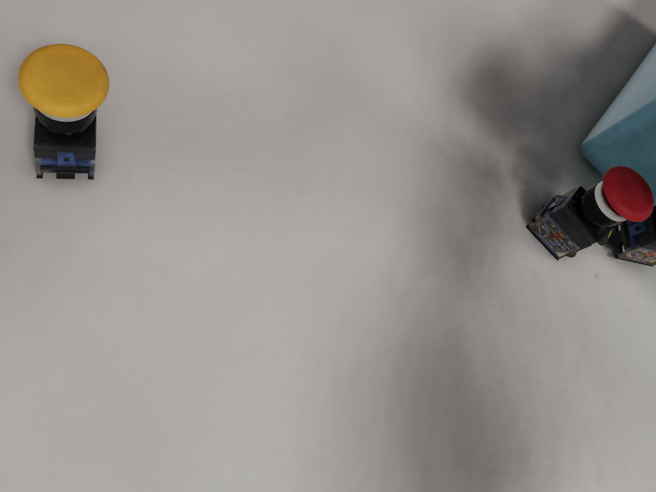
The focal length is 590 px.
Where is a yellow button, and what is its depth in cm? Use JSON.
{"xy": [57, 71], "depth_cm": 26.3}
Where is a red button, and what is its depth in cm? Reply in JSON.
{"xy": [570, 215], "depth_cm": 39.5}
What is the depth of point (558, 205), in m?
0.408
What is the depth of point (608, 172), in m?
0.372
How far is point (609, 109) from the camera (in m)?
0.511
